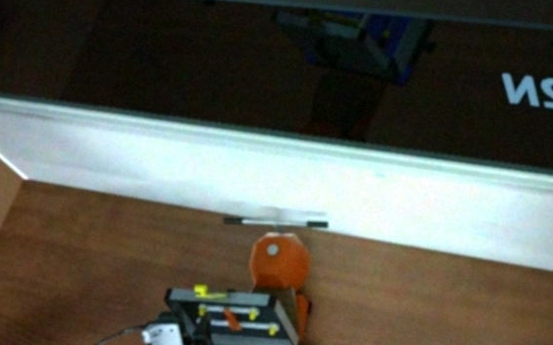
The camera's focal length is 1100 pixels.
### How far away from the viewer does point (163, 174) sit, in m? No need to be exact. Answer in JSON.
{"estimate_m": 2.4}

### Do you think point (503, 198) or point (215, 194) is closer to the camera? Answer in JSON.
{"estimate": "point (503, 198)"}

### What is the true 3D distance from point (226, 187) to point (283, 274), in m? No need to be exact. Answer in JSON.
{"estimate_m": 0.2}

### If I'm looking through this camera, how far away is point (226, 187), in m? No need to be exact. Answer in JSON.
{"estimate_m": 2.4}

### How far apart are point (163, 174) and point (377, 282) in real space, point to point, in m? No need to be exact. Answer in JSON.
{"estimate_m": 0.5}

### Could you tell me how far apart point (503, 198) and point (167, 163) really are, in m? No need to be exact. Answer in JSON.
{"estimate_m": 0.7}

